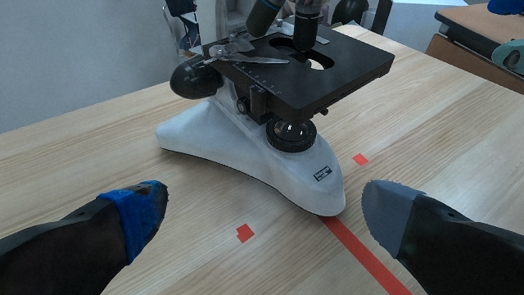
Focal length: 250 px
**Robot self-check: advance 7 cm in gripper direction; still short of pixel 317,251?
A) No B) Yes**
B

**Pixel 317,251 left of the gripper?
A) No B) Yes**
A

**Is pixel 201,10 on the left or right of the gripper as seen in the photo?
A) left B) right**
A

**how to center the jaws on pixel 341,97? left or right, up or down, how much
A) right 6.8 cm, then up 1.5 cm B) left 6.8 cm, then up 1.5 cm**
A

**How far must the jaws travel forward to reach the level of pixel 201,10?
A) 24.9 cm B) 12.1 cm**
A

**To point directly at pixel 201,10, which way does the arm need to shift in the wrist camera view, upward or downward?
A) up B) down**
A

